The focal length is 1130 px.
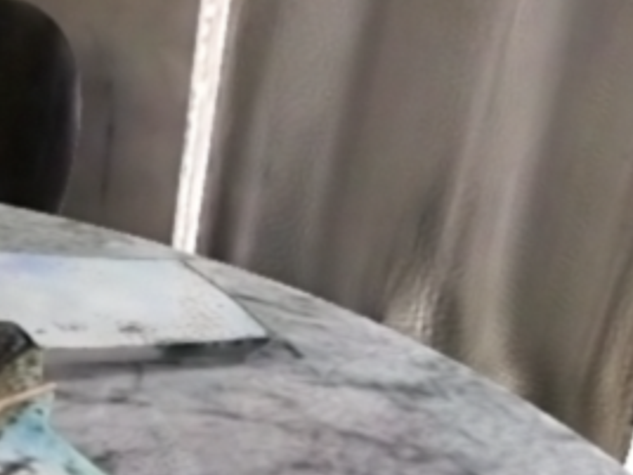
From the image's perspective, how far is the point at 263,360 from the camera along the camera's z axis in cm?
53.5

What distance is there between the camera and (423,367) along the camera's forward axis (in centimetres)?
55.4

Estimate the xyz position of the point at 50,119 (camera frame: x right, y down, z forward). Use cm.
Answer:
(-34.9, -15.8, 155.3)

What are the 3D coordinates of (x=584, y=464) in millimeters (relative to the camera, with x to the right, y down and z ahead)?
(112, 95, 466)

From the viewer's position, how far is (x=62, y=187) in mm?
1558

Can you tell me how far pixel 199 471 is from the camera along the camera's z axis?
1.377 ft

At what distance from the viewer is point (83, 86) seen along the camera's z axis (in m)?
1.70

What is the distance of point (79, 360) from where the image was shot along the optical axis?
493 millimetres

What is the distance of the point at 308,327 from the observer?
58.9 centimetres

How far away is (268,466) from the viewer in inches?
16.92

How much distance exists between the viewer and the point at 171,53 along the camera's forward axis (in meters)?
1.65

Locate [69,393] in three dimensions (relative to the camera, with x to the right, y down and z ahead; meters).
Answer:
(-0.098, 0.062, 0.472)
